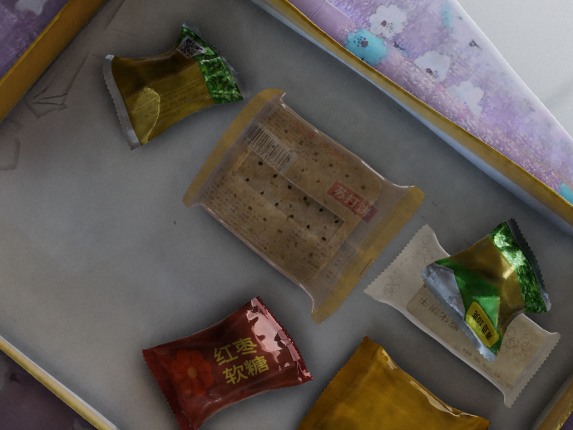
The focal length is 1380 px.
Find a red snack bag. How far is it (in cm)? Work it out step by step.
Pixel: (243, 343)
Edges: (164, 394), (290, 336)
Apparent size = √((290 - 164)² + (394 - 336)²) = 139 px
Real size ≈ 6.9 cm
Distance from the camera = focal length · real size / apparent size = 1380 · 6.9 / 139 = 68.5 cm
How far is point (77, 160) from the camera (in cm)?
72.9
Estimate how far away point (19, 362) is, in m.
0.665
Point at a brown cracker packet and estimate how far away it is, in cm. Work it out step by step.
Pixel: (288, 207)
Edges: (220, 138), (374, 261)
Apparent size = √((374 - 220)² + (261 - 138)²) = 197 px
Real size ≈ 10.2 cm
Distance from the camera = focal length · real size / apparent size = 1380 · 10.2 / 197 = 71.5 cm
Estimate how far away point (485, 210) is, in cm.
71.6
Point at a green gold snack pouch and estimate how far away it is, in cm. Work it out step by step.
Pixel: (173, 96)
Edges: (114, 104), (223, 55)
Apparent size = √((223 - 114)² + (104 - 55)²) = 120 px
Real size ≈ 6.3 cm
Distance from the camera = focal length · real size / apparent size = 1380 · 6.3 / 120 = 72.5 cm
